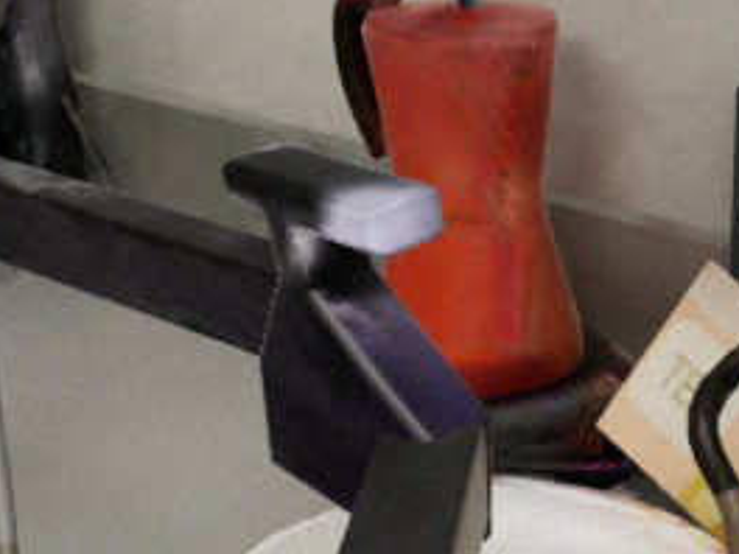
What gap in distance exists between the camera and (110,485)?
3.132ft

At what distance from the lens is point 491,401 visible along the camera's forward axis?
921mm

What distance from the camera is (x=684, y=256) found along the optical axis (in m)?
0.976

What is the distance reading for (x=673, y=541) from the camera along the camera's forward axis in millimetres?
841

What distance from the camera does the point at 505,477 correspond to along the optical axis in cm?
91.1

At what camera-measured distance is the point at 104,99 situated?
1.304 meters

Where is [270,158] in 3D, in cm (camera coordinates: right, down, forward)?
(-2.1, -2.6, 39.4)

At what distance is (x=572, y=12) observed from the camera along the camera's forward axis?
1.004 meters

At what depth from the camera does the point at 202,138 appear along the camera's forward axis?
1238 mm

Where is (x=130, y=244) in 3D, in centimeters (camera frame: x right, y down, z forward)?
(-5.6, -0.8, 42.9)

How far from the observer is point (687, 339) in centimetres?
88.6
